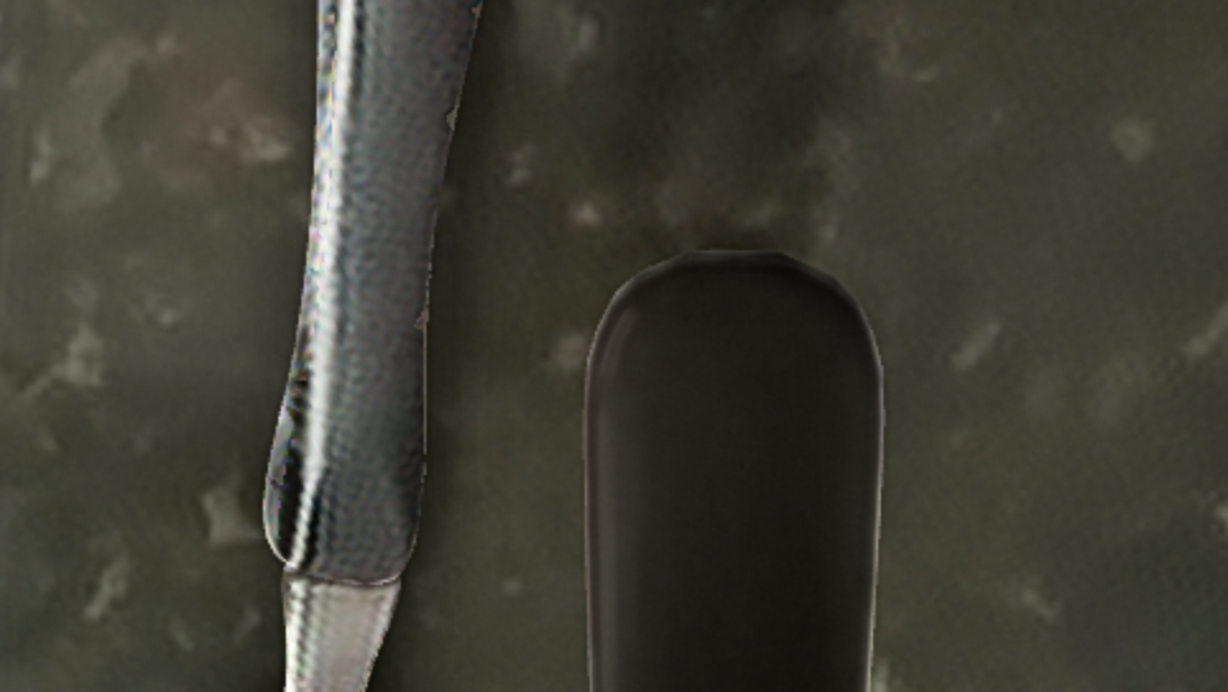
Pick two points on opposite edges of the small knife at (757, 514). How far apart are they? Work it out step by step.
Real span ≈ 1.8 cm
Opposite edges: (585, 514), (880, 514)
Span in pixels = 880 - 585 = 295 px
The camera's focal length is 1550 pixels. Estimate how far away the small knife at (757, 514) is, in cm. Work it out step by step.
Distance from the camera = focal length * real span / span in pixels = 1550 * 1.8 / 295 = 9.5 cm
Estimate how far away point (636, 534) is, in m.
0.10
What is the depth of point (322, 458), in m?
0.17
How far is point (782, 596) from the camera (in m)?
0.10
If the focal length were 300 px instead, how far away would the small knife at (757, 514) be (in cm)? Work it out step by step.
Distance from the camera = focal length * real span / span in pixels = 300 * 1.8 / 295 = 1.8 cm
